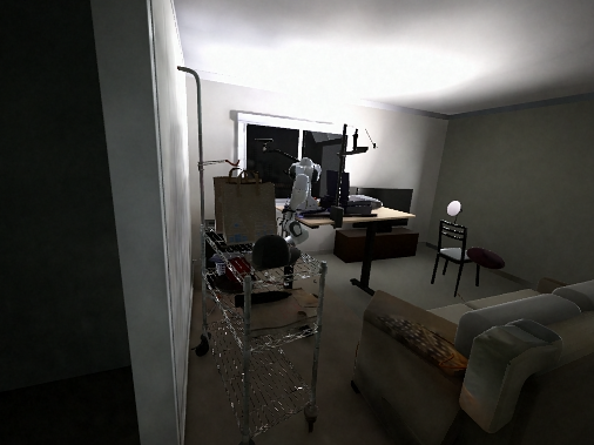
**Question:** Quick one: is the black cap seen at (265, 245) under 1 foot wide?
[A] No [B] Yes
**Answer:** [B]

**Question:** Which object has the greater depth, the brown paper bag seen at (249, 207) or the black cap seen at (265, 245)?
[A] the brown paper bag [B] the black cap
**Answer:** [A]

